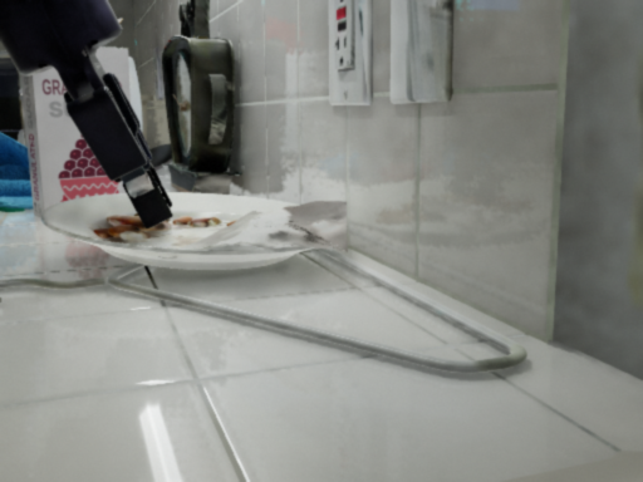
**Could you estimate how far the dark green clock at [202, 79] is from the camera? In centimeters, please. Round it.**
80 cm

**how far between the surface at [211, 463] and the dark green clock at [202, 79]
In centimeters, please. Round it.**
65 cm

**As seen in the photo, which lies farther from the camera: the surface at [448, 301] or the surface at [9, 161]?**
The surface at [9, 161]

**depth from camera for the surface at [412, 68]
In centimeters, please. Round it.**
40 cm

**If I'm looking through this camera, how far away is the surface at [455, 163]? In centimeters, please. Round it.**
37 cm

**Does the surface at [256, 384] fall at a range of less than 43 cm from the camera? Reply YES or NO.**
YES

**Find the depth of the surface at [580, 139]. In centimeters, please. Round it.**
29 cm

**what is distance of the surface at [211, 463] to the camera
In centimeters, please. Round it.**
20 cm

